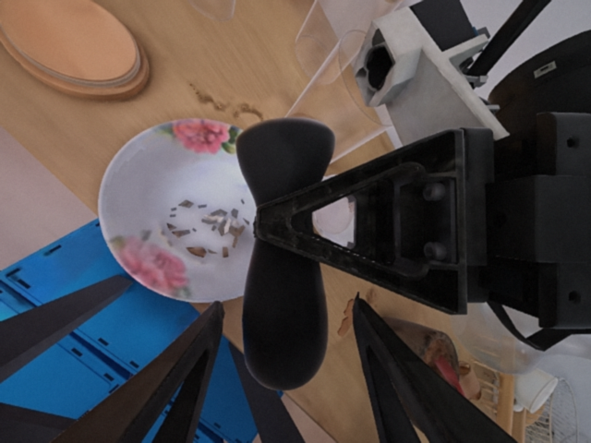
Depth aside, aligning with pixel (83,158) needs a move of 8.2 inches to the left and 2.1 inches up.
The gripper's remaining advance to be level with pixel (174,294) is 2.1 inches.
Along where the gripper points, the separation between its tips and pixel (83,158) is 5.0 inches.
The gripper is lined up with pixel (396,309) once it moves 8.7 inches to the right and 10.5 inches down.
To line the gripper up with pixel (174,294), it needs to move 4.4 inches to the left.
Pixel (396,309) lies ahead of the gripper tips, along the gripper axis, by 7.3 inches.
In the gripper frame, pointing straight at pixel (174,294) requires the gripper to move down.
